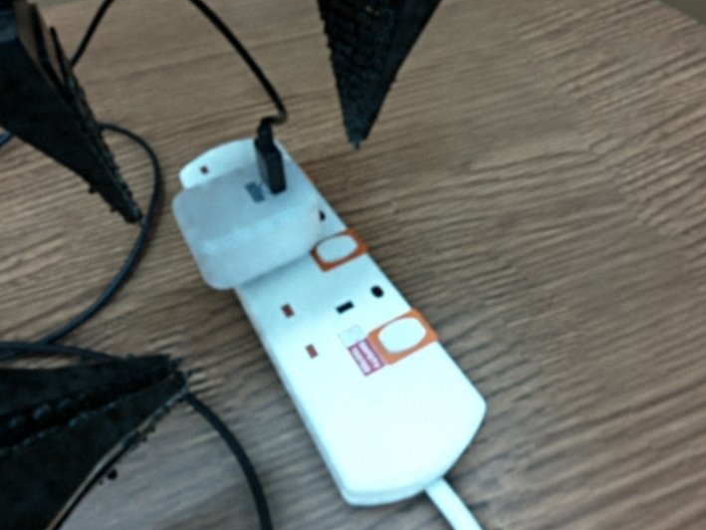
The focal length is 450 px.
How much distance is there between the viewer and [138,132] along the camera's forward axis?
315mm

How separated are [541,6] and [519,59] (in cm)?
9.6

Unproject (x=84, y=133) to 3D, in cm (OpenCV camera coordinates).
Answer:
(-7.2, -3.5, 11.6)

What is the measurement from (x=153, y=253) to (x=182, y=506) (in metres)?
0.136

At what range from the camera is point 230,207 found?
7.34 inches

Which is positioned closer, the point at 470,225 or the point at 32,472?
the point at 32,472

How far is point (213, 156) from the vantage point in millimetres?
254

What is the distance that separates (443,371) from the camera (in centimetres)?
17.8

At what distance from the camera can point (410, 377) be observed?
0.176 meters

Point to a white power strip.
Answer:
[306,306]

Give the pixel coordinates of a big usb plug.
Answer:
[276, 172]

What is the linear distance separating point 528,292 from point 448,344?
53 mm

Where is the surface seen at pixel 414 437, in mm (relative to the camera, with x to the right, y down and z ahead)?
(21, 62, 162)

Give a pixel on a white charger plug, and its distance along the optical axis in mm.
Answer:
[221, 214], 184 mm

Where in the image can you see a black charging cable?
[15, 348]

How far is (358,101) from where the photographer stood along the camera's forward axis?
0.176 meters

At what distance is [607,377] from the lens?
209 mm

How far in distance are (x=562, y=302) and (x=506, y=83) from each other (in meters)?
0.195

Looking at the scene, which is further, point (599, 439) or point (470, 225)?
point (470, 225)

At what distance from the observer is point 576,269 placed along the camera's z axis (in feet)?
0.805

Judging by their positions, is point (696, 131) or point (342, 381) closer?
point (342, 381)
